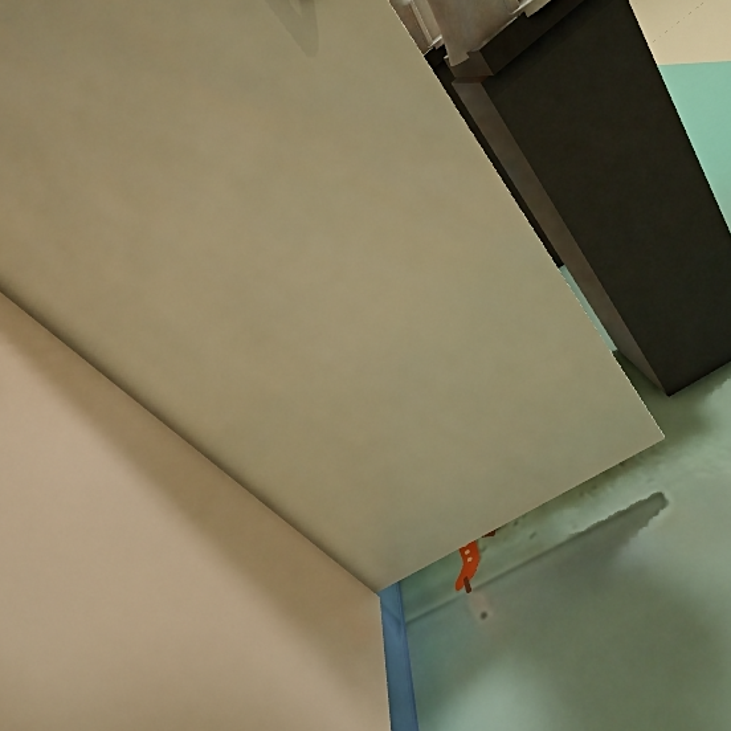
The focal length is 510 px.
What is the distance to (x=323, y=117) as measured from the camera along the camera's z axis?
14.67 inches

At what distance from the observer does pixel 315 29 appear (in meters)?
0.344

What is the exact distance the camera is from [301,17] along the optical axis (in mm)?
341

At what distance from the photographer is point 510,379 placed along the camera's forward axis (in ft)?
1.629

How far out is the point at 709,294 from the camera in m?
0.593

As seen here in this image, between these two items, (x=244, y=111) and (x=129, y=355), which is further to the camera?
(x=129, y=355)

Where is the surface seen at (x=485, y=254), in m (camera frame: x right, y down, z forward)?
(0.103, -0.095, 0.431)

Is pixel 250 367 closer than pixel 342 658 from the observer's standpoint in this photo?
Yes

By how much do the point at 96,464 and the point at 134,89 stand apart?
28.7 cm

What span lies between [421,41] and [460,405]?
2.192ft

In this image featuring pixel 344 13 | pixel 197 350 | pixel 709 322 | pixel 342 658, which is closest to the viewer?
pixel 344 13

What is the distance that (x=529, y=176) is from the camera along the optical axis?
548 millimetres

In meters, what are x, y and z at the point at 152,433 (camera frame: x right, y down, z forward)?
(-0.201, 0.064, 0.479)

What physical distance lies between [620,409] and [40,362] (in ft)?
1.779

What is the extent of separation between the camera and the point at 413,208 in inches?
16.12

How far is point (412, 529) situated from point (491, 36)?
51.5 centimetres

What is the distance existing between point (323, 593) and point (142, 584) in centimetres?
22.9

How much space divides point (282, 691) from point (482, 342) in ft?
1.141

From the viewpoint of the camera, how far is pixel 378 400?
504 millimetres

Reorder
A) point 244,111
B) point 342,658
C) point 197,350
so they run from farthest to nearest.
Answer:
1. point 342,658
2. point 197,350
3. point 244,111

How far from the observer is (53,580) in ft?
1.076

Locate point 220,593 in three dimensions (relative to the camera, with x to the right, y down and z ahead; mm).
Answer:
(-124, 194, 435)

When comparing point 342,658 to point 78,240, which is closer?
point 78,240
